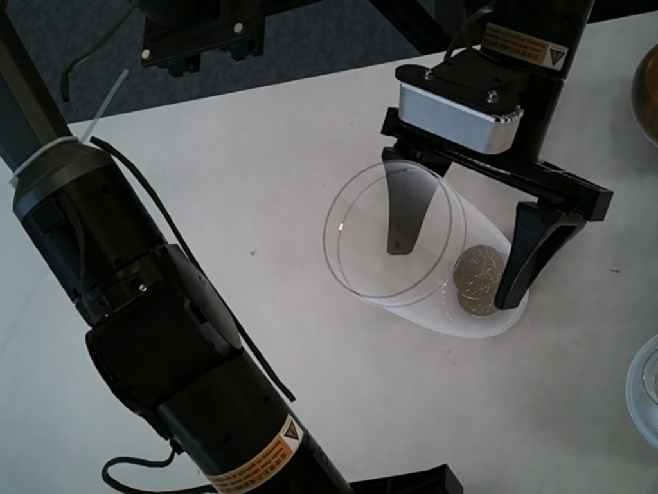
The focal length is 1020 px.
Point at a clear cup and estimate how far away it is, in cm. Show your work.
Location: (447, 264)
Opposite edges: (390, 311), (465, 200)
Apparent size = √((465 − 390)² + (311 − 200)²) = 134 px
Physical size ≈ 8.0 cm
Distance from the camera = focal length × physical size / apparent size = 1020 × 8.0 / 134 = 60.9 cm
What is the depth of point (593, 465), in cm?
64.9
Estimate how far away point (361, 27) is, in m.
1.784
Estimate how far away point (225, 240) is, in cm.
85.4
